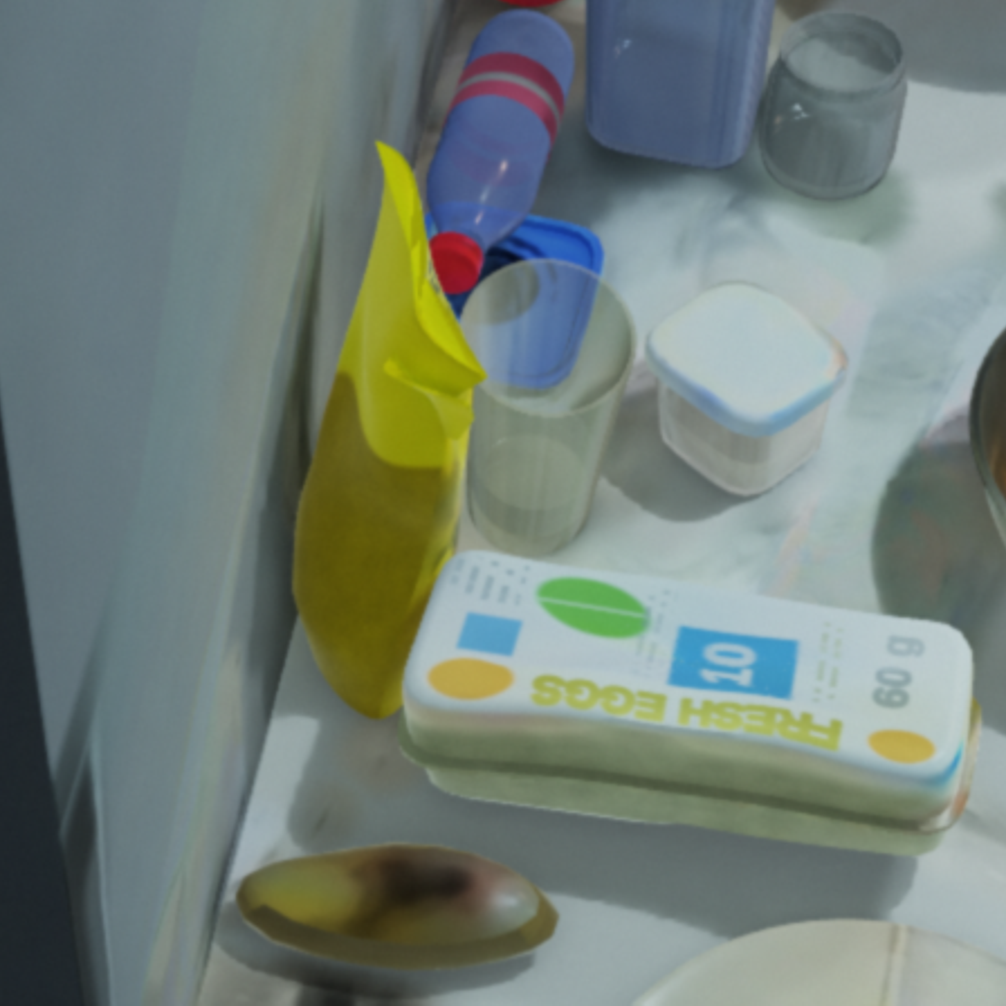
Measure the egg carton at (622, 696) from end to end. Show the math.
Physical size ≈ 25.5 cm
Edge pixels: (406, 663), (976, 751)
Apparent size = √((976 - 406)² + (751 - 663)²) = 577 px
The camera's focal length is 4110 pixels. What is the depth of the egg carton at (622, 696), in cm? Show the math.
Distance from the camera = focal length × physical size / apparent size = 4110 × 25.5 / 577 = 181.6 cm
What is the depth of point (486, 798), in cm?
186.7
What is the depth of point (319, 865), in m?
1.823
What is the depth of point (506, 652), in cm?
182.2
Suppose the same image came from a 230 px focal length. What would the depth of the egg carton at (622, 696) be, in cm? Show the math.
Distance from the camera = focal length × physical size / apparent size = 230 × 25.5 / 577 = 10.2 cm
